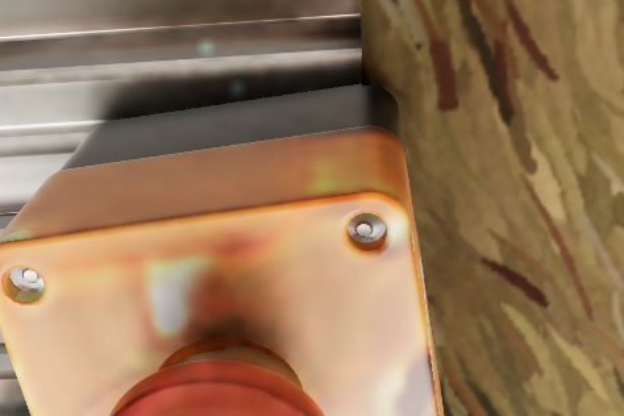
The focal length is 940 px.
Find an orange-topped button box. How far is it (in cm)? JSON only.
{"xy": [167, 317], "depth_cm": 16.6}
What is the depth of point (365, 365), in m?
0.170
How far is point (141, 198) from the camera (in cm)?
16.9
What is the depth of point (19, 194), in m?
0.228
